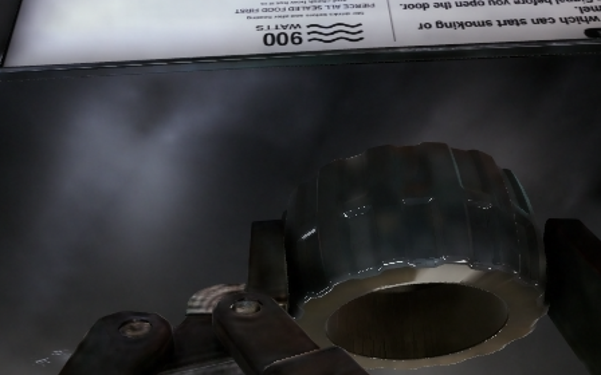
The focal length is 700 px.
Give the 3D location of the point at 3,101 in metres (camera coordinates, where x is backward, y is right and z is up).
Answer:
(-0.183, -0.080, 0.023)

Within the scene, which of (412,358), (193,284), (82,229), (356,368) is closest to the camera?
(356,368)

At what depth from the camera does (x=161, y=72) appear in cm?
17.7

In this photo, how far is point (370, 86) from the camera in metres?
0.186

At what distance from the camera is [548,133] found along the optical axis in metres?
0.205

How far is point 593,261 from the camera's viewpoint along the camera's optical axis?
5.59 inches

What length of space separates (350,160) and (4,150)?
0.353ft

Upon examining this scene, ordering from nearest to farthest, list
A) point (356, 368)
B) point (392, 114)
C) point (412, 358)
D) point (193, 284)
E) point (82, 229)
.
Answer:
1. point (356, 368)
2. point (412, 358)
3. point (392, 114)
4. point (82, 229)
5. point (193, 284)

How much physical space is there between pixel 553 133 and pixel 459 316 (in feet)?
0.214

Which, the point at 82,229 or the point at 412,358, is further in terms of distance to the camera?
the point at 82,229

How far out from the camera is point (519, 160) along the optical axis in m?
0.214

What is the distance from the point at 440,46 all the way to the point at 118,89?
0.272 feet

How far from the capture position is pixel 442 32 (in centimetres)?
18.3

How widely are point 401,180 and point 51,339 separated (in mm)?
218

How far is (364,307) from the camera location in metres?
0.179

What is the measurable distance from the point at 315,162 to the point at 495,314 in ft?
0.236

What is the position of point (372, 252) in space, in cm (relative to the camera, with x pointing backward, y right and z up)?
(-13.9, 1.4, -1.3)

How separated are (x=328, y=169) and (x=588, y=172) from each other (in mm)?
105

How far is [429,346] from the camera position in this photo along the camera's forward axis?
0.175 metres

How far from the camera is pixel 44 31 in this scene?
18.4cm

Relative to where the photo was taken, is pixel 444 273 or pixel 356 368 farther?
pixel 444 273

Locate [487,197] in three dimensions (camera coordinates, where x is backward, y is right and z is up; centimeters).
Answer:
(-14.4, 3.8, -0.2)

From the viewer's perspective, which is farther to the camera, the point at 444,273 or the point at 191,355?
the point at 444,273
